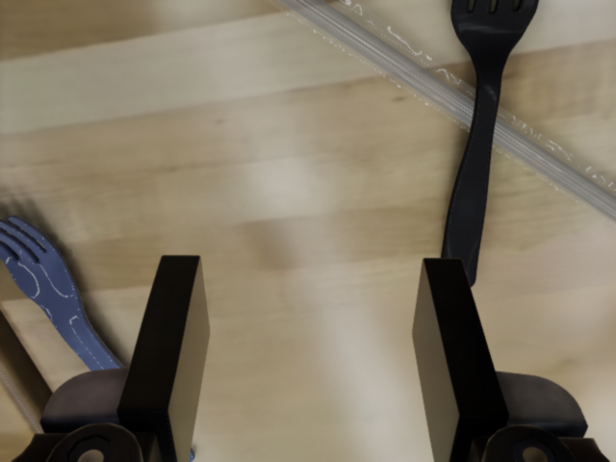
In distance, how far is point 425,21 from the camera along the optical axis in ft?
0.65

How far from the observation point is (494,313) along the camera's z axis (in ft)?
0.89

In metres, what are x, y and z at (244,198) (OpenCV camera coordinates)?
(-0.025, -0.013, 0.242)

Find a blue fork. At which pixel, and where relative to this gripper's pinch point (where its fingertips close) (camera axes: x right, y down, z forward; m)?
(40,283), offset (-0.116, 0.011, 0.142)

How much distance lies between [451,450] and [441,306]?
0.02m

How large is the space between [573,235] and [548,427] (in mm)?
173

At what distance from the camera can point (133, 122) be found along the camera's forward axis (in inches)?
8.85

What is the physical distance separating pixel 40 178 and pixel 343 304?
0.14m

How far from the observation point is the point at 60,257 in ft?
0.84

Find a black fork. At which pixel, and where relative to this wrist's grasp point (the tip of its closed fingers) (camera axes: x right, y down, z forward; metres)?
(467, 195), offset (0.059, -0.025, 0.107)

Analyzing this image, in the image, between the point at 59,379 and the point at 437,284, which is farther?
the point at 59,379

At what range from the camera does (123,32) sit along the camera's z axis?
20.6 centimetres

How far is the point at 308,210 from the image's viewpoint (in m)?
0.24

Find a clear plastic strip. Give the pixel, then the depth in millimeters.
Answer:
[442,86], 204 millimeters

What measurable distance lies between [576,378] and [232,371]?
16.5 cm

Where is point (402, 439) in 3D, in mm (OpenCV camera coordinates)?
(50, 110, 323)

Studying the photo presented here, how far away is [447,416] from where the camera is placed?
0.10m

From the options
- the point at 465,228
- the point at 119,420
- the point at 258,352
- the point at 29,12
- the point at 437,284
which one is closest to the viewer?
the point at 119,420

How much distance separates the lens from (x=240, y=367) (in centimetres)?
29.7

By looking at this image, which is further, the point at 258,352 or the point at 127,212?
the point at 258,352
